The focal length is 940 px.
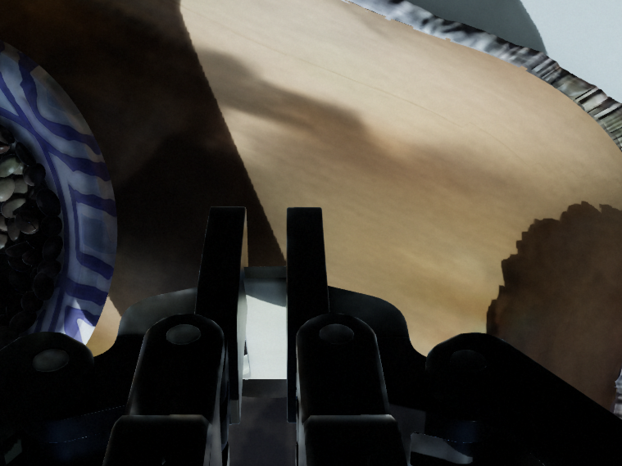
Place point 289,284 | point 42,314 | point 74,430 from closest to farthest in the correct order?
point 74,430 < point 289,284 < point 42,314

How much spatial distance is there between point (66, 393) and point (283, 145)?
0.791 feet

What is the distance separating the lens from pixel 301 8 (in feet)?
1.114

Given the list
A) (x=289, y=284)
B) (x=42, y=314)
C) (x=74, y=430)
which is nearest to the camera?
(x=74, y=430)

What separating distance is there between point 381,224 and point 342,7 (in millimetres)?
84

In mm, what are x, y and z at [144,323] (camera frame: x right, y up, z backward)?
(-26, -14, -149)

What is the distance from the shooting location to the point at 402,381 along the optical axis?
138 millimetres

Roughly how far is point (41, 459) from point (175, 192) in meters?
0.227

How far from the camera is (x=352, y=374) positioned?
0.130m

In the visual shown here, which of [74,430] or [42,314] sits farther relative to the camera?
[42,314]

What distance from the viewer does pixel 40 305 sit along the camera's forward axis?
1.121 ft

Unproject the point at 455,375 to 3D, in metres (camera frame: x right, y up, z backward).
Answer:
(0.020, -0.020, -0.130)

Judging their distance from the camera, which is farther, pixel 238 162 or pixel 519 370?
pixel 238 162

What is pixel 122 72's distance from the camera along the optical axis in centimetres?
35.9

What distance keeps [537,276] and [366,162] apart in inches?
3.09

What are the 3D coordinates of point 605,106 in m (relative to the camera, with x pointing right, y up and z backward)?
(0.101, 0.044, -0.325)

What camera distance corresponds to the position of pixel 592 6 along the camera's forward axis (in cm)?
38.7

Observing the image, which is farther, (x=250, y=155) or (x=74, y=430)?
(x=250, y=155)

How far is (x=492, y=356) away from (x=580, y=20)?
0.286m

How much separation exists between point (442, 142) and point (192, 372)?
9.73 inches

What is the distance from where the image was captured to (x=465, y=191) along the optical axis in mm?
365

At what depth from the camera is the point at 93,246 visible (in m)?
0.319

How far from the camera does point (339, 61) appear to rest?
0.352 metres
